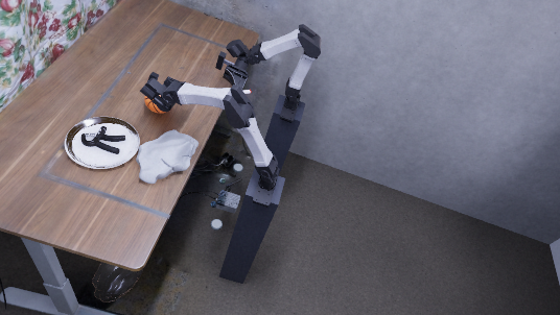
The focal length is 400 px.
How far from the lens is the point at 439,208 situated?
2.978 m

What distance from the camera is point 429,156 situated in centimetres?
266.2

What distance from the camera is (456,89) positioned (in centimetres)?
223.3

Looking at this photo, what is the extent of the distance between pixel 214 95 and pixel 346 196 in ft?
5.588

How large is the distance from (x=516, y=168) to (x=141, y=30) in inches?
95.41

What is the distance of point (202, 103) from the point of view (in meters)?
1.408

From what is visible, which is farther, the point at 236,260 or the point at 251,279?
the point at 251,279

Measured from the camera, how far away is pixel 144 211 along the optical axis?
1477 mm

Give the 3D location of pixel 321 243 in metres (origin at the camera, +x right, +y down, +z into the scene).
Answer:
(0.272, 0.552, 2.561)

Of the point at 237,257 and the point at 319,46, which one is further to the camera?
the point at 237,257

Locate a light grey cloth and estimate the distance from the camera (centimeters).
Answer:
(167,155), 156.3 centimeters

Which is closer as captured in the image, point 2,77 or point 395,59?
point 2,77

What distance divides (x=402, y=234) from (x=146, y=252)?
1902mm

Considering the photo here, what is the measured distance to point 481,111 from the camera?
2.295 meters

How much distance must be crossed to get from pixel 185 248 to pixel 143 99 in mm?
952

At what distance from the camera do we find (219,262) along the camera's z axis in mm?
2338

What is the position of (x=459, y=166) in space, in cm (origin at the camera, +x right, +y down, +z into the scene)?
(123.1, 6.1, 265.7)

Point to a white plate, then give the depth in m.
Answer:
(88, 153), 1.564 m

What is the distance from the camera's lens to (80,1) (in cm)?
187.2
